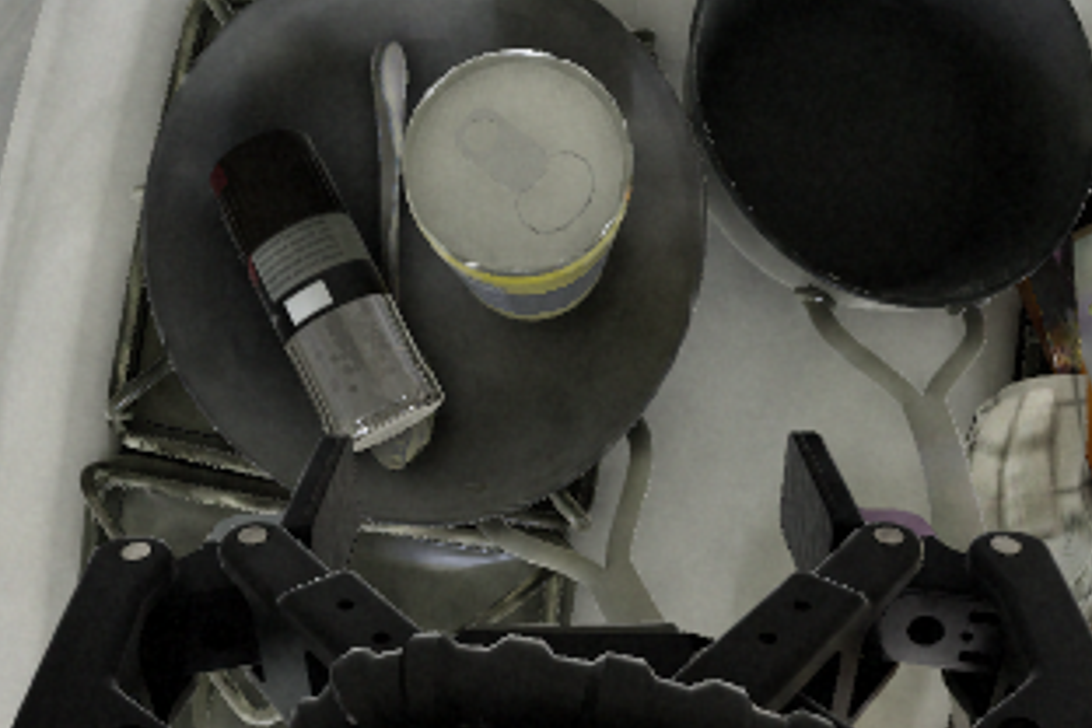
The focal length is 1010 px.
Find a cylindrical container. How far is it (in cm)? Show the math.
Location: (355, 334)
Edge pixels: (258, 168), (394, 433)
Size in pixels = sqrt((394 - 258)^2 + (433 - 168)^2) = 298 px
Physical size ≈ 10.5 cm
Distance = focal length * physical size / size in pixels = 1010 * 10.5 / 298 = 35.6 cm
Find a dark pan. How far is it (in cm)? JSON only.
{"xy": [946, 113], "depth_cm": 42.6}
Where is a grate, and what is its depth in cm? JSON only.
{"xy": [152, 372], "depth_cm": 38.1}
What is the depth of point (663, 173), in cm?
36.0
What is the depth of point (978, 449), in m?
0.37
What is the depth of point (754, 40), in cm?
42.8
